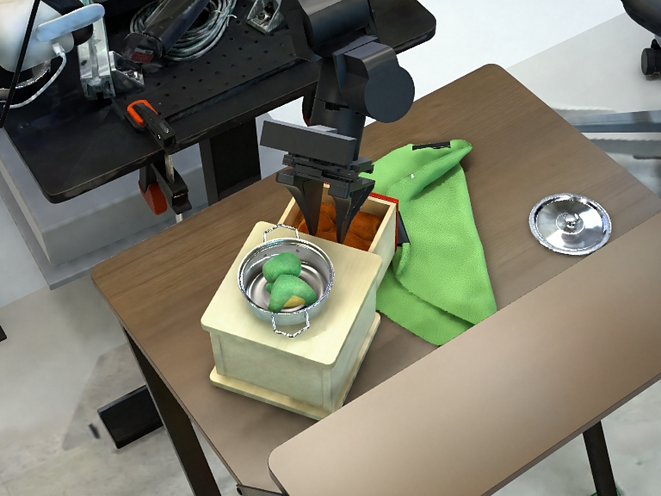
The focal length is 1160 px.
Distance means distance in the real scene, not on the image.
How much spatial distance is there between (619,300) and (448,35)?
65.56 inches

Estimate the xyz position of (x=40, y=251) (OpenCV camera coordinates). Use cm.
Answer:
(-52.5, 0.5, 210.2)

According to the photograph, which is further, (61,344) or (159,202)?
(61,344)

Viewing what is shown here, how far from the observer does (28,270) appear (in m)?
2.306

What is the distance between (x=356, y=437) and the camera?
3.527 ft

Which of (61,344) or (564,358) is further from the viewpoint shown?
(61,344)

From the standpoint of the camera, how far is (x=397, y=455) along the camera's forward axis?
1063 mm

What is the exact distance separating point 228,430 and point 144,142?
445 millimetres

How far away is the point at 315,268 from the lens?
1.222 meters

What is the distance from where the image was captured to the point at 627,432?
79.77 inches

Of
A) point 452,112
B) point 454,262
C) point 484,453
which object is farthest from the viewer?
point 452,112

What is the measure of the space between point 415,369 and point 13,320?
1.303 meters

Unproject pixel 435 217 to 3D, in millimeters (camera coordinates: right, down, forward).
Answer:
(128, -37, 1405)

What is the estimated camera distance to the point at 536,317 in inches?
45.60

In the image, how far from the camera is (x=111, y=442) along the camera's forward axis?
2.044 metres

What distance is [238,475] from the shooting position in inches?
47.02

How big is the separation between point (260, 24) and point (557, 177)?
0.467 meters
